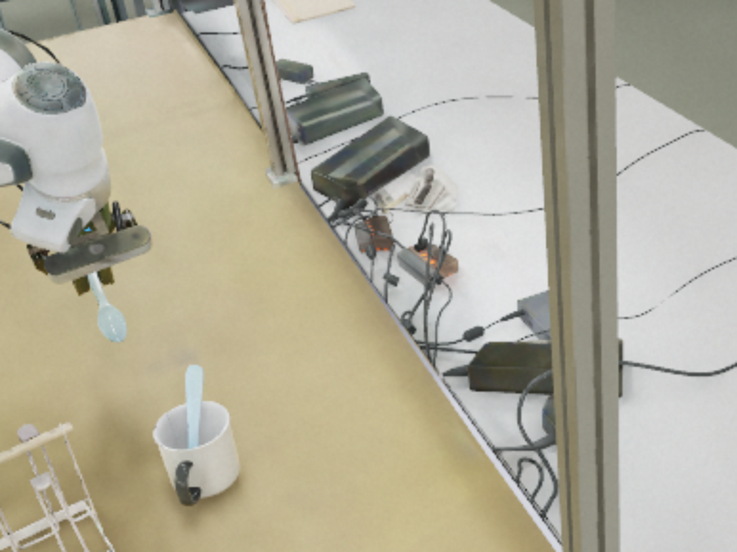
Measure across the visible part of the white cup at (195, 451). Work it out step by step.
True size ≈ 8.8 cm
Endpoints: (164, 464), (232, 438)
Apparent size = √((232 − 164)² + (464 − 438)²) = 73 px
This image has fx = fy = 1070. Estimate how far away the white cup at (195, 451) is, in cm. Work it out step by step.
Depth = focal length × true size ÷ apparent size = 1070 × 8.8 ÷ 73 = 129.0 cm
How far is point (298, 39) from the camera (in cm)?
274.0
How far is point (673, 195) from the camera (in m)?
1.852
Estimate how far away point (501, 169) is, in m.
2.011
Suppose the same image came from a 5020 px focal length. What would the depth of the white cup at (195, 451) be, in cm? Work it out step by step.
Depth = focal length × true size ÷ apparent size = 5020 × 8.8 ÷ 73 = 605.2 cm
